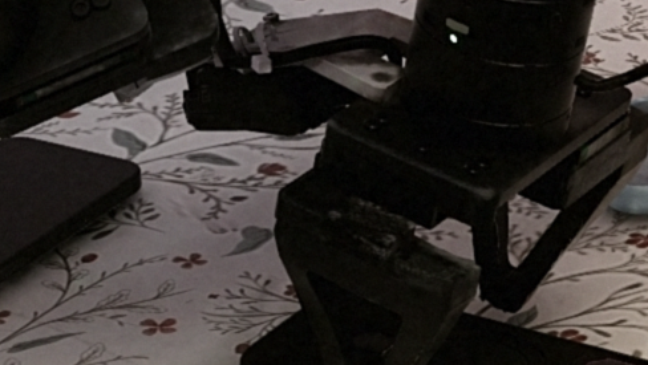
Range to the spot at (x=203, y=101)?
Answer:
1.096m
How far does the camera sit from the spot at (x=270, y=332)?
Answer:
1.132m
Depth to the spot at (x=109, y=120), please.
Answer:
1.339m
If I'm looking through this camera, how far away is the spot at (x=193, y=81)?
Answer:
1.111m
